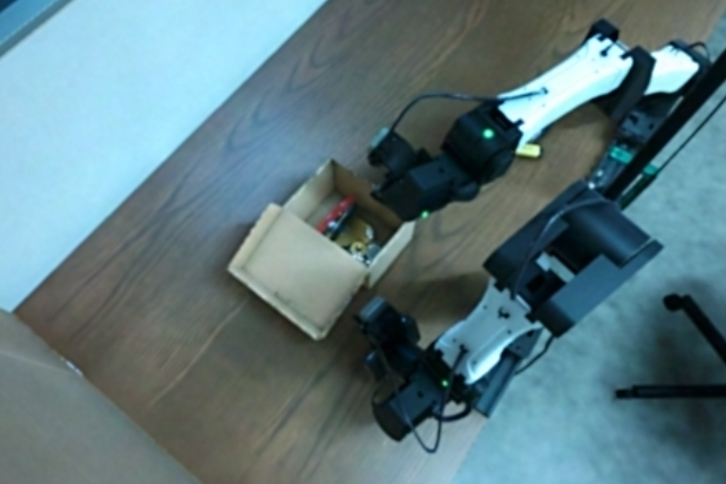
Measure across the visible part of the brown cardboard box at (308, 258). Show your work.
Actual span ≈ 28.4 cm
Edge pixels: (271, 305), (371, 183)
Span in pixels = √((371 - 271)² + (305 - 183)²) = 158 px
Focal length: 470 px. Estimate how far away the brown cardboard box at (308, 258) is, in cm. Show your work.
Depth = focal length · actual span / span in pixels = 470 · 28.4 / 158 = 84.5 cm
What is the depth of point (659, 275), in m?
1.594
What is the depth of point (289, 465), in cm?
73.9
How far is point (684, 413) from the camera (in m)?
1.415
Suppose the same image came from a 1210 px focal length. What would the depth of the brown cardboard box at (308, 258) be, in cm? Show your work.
Depth = focal length · actual span / span in pixels = 1210 · 28.4 / 158 = 217.5 cm
